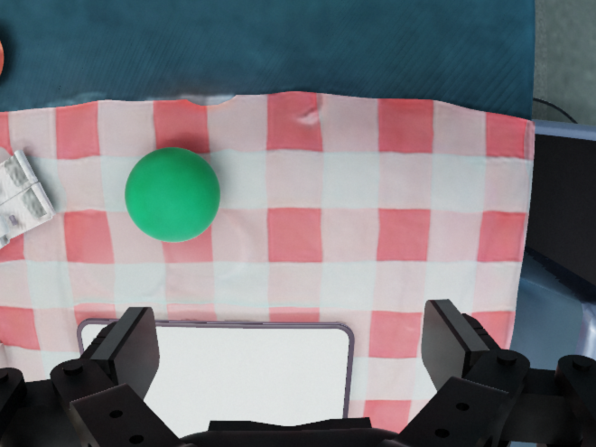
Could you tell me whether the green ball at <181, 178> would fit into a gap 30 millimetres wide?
no
